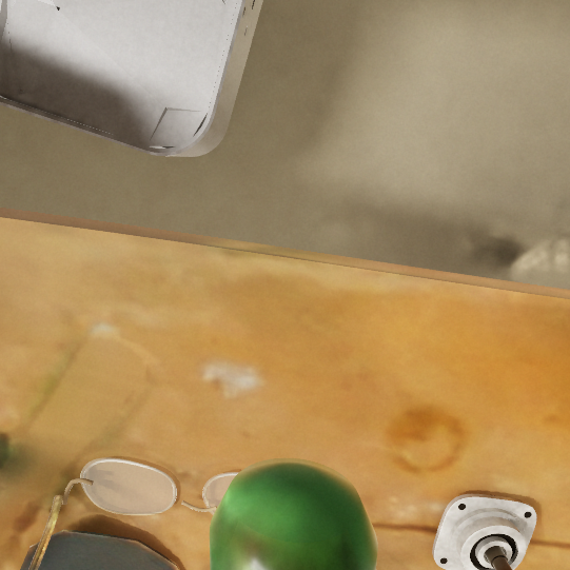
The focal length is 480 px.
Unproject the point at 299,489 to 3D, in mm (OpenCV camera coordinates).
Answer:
(2, 34, 77)

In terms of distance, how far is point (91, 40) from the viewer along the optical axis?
405mm

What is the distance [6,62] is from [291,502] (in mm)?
467

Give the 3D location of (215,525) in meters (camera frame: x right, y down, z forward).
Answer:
(-0.012, 0.041, 0.077)

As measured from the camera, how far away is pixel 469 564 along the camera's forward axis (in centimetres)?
27.6

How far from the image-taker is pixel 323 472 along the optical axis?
8.4 cm

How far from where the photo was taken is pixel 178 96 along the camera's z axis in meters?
0.42

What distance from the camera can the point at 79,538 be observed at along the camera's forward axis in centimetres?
26.2

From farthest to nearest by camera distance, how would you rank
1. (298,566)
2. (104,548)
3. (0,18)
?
(0,18)
(104,548)
(298,566)

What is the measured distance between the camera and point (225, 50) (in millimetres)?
413

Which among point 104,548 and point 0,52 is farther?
point 0,52

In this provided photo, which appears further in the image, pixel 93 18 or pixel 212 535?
pixel 93 18

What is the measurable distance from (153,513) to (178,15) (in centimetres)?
38.2

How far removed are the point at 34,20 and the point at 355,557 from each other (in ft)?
1.55

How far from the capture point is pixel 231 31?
410mm

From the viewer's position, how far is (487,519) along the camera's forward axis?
27.5cm

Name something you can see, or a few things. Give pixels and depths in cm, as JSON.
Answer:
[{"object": "green screwdriver", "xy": [285, 557], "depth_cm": 6.8}, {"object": "eyeglasses", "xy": [119, 493], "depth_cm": 26.8}]
